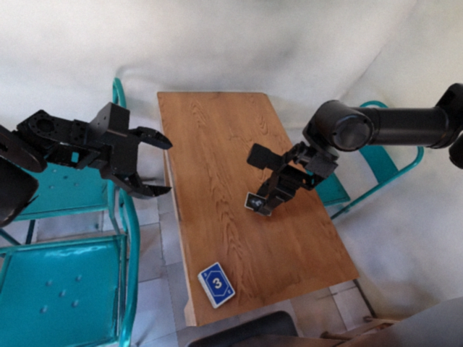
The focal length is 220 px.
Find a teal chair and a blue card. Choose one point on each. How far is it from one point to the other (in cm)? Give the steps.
Teal chair: pixel (380, 170), depth: about 102.8 cm
Blue card: pixel (217, 283), depth: about 53.9 cm
Gap across the image: about 77.0 cm
Depth gap = 102.8 - 53.9 = 48.9 cm
Straight-line distance = sqrt(gap across the image^2 + depth gap^2) = sqrt(77.0^2 + 48.9^2) = 91.2 cm
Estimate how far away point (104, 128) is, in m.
0.299
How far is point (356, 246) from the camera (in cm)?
130.2
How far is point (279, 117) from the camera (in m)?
1.255
